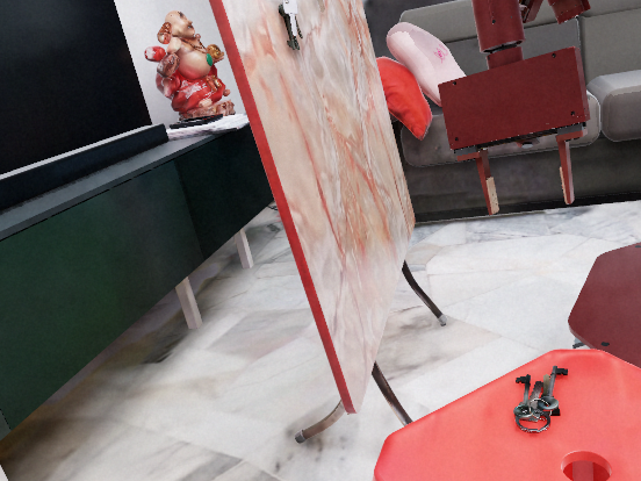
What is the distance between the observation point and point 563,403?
0.50 m

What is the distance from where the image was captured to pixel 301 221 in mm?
787

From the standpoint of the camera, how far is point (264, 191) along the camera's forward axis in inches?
87.53

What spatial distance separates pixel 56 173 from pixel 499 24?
1219mm

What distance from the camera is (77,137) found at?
1713mm

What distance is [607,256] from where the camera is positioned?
46.73 inches

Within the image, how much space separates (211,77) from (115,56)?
38.8 centimetres

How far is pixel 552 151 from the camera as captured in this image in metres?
2.05

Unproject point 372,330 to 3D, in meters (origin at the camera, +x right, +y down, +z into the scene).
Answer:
(0.097, 0.167, 1.021)

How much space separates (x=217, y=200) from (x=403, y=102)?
75.5 cm

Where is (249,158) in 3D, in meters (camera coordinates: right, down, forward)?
(-0.270, -0.312, 2.124)

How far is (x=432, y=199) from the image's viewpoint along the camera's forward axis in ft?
7.39

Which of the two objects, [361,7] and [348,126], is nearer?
[348,126]

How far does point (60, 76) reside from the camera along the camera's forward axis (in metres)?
1.68

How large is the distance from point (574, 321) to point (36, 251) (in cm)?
106.6

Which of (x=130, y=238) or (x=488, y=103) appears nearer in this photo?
(x=488, y=103)

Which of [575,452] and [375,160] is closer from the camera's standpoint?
[575,452]
